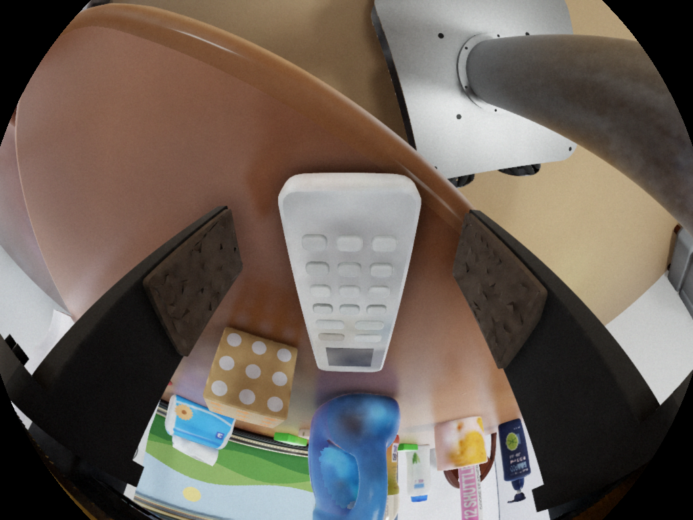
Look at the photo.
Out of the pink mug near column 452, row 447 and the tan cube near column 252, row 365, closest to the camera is the tan cube.
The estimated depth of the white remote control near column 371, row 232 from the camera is 8.3 cm.
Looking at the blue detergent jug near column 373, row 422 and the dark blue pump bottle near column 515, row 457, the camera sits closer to the blue detergent jug.
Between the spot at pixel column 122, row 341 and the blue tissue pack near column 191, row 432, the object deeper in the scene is the blue tissue pack near column 191, row 432.
